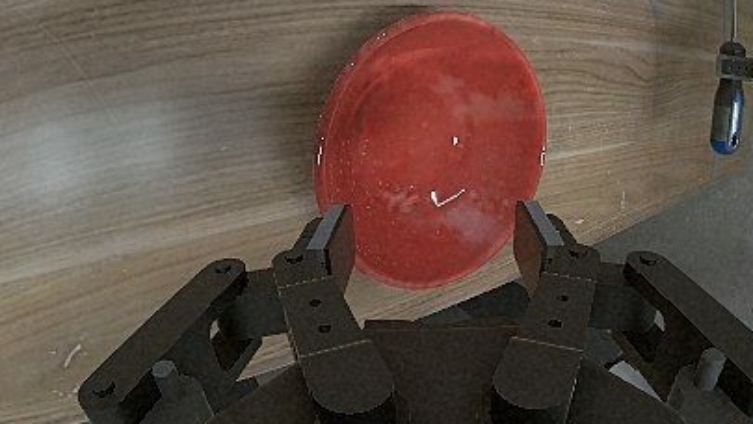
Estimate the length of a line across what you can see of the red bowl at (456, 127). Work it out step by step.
Real size ≈ 16.1 cm
Edges: (429, 11), (429, 290)
Size in pixels = 290 − 11 = 279 px
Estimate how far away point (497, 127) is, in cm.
30.8
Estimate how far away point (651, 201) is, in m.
0.539
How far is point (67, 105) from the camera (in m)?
0.172
